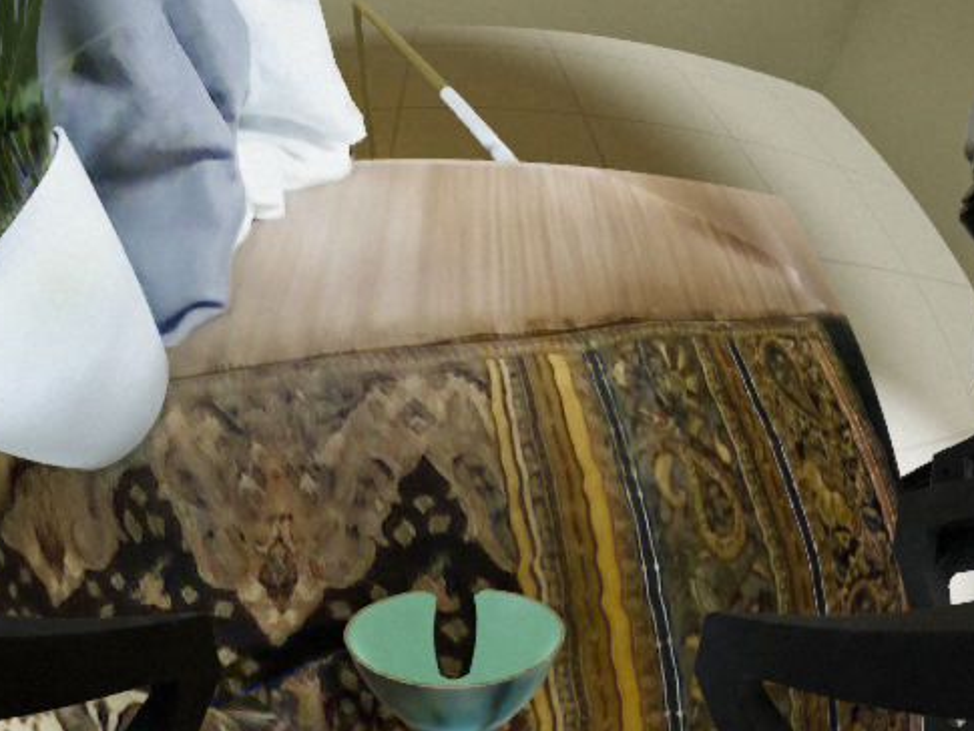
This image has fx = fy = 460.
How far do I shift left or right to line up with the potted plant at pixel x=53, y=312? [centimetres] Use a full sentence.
The left/right gap between the gripper fingers and the potted plant measures 15.6 centimetres left.
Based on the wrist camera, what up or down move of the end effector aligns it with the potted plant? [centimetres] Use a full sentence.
In the eye-in-hand camera, the up/down gap between the gripper's aim and the potted plant is 7.1 centimetres up.
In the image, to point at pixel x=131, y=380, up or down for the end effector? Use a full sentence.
From the wrist cam's viewpoint, getting the tool on pixel x=131, y=380 means going up.
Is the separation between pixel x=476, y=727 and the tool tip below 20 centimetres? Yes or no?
yes
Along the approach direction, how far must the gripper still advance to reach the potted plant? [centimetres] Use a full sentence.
For the fingertips to be even with the potted plant, the arm must advance 6.3 centimetres.
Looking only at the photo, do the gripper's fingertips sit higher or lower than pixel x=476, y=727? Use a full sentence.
In the photo, the gripper's fingertips appear higher than pixel x=476, y=727.
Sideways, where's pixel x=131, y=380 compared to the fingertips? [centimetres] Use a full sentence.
The TCP must translate sideways to align with pixel x=131, y=380, by 16.4 centimetres left.
